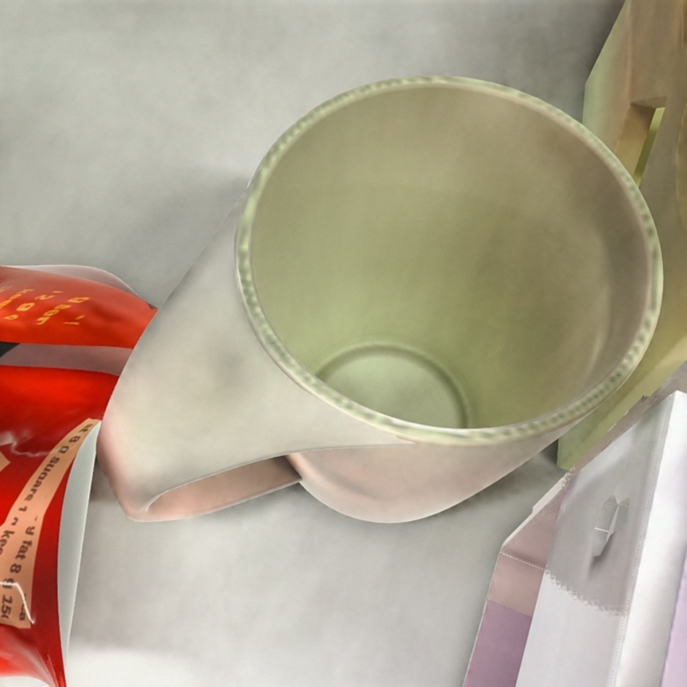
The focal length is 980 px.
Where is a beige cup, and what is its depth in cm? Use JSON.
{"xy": [435, 200], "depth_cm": 24.0}
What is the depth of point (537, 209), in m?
0.23
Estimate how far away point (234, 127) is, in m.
0.32
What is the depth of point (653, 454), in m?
0.14
